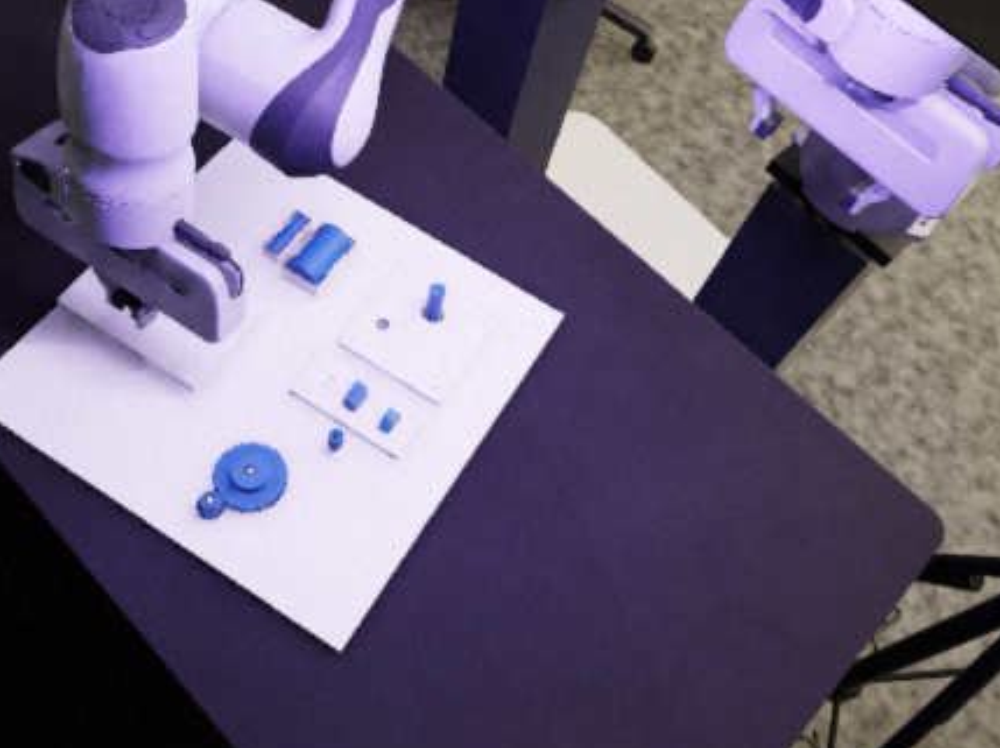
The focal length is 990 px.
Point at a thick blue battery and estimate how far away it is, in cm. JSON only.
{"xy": [332, 238], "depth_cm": 92.9}
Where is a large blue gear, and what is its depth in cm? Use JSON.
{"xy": [248, 490], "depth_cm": 80.7}
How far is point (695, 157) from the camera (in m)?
2.15
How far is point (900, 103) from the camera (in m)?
0.65
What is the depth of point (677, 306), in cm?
100.3
